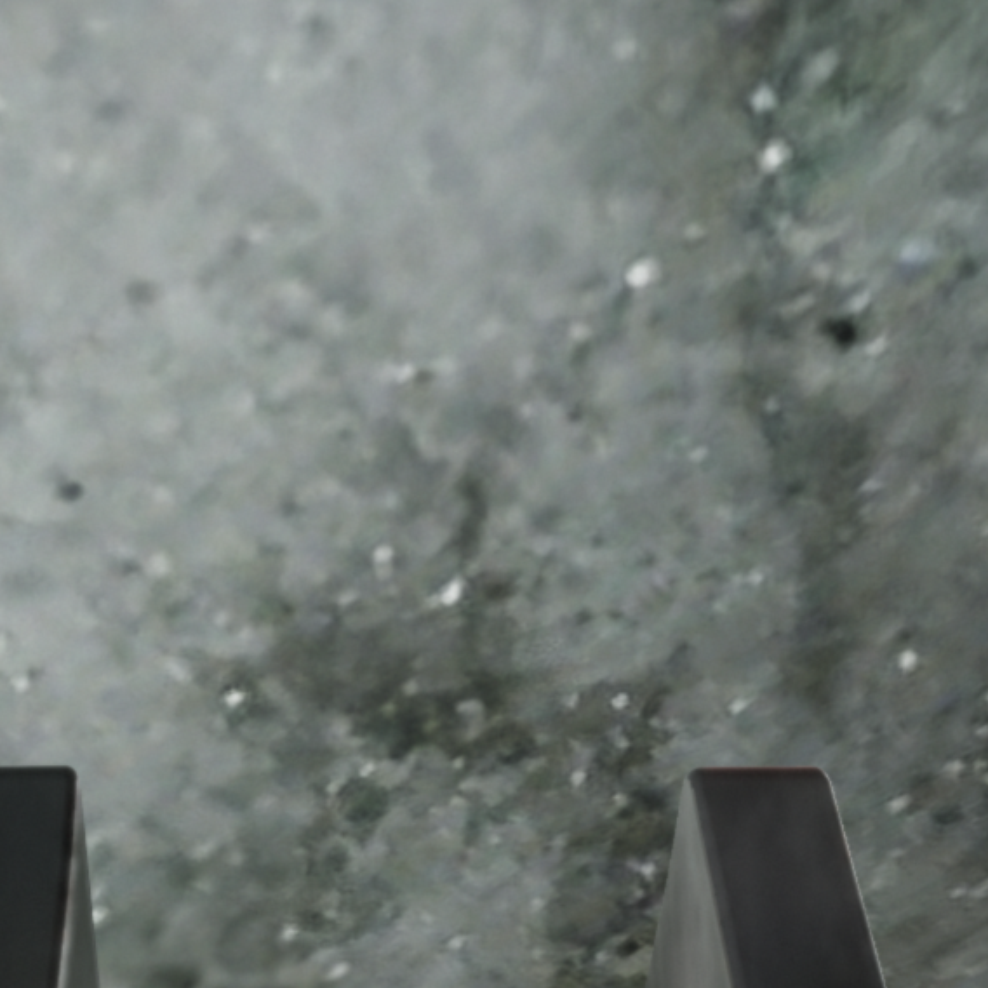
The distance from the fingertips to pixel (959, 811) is 22.6 cm.
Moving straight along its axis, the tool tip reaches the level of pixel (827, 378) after 13.9 cm.
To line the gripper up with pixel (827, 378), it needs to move 6.4 cm right.
